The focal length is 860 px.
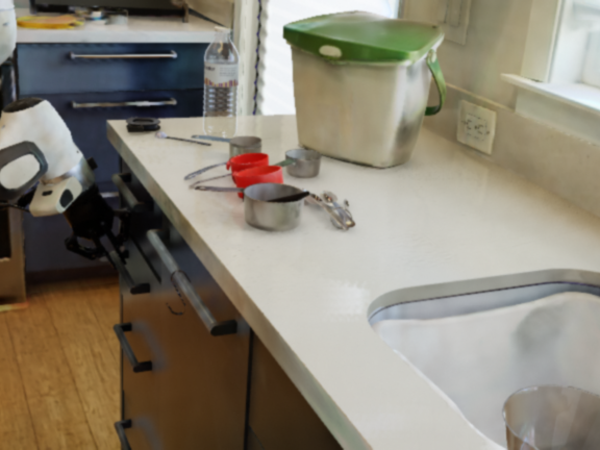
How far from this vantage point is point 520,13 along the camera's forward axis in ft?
4.95

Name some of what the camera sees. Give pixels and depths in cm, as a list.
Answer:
- red measuring cup [268, 172]: 133.7 cm
- clear water bottle [218, 114]: 159.1 cm
- large steel measuring cup [251, 199]: 117.9 cm
- silver bin [357, 54]: 141.5 cm
- drawer [113, 60]: 274.6 cm

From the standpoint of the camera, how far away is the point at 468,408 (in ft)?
3.63

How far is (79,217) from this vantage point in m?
1.52

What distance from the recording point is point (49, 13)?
10.105 feet

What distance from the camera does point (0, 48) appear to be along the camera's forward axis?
1351mm

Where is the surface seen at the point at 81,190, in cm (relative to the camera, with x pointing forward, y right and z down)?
(148.9, -37.4, -6.0)

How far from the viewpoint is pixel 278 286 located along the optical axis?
102.7cm

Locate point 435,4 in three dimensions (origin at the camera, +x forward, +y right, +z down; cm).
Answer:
(174.4, 27.5, -44.6)

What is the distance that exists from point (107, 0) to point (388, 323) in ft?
7.97

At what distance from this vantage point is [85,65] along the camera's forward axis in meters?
2.71

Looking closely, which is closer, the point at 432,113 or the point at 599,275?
the point at 599,275

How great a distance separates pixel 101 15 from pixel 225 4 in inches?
16.06

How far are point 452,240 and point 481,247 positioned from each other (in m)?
0.04

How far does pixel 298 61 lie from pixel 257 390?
683 millimetres

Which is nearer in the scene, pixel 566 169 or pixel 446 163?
pixel 566 169

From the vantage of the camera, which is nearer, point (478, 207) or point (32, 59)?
point (478, 207)

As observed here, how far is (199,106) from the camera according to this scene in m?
2.93
